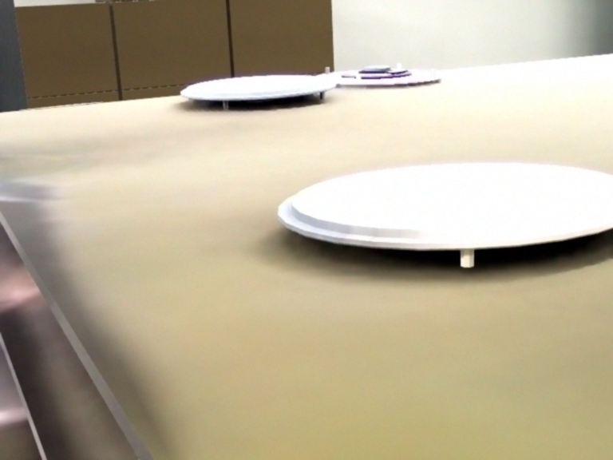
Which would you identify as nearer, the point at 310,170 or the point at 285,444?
the point at 285,444

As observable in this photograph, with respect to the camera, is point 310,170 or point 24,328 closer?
point 24,328

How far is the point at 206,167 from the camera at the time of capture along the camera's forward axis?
0.305 meters

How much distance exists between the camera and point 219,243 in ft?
0.682

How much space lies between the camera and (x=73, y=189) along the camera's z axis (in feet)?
0.916

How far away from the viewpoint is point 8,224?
0.238m

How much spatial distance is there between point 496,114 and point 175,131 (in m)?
0.150

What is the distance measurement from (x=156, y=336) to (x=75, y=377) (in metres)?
0.041

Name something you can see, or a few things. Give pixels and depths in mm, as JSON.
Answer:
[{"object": "white disc", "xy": [510, 194], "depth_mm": 198}]

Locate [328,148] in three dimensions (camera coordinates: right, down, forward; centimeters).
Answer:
(0.9, -3.2, 33.1)

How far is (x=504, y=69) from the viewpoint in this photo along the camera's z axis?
585mm

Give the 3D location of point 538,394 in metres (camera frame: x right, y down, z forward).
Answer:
(0.033, 0.024, 0.121)

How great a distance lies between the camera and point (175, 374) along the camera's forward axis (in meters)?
0.134

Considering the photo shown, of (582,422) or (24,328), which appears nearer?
(582,422)

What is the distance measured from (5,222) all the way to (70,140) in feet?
0.451

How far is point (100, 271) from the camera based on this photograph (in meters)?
0.190

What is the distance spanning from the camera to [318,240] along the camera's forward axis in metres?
0.205

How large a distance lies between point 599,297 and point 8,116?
1.261 feet
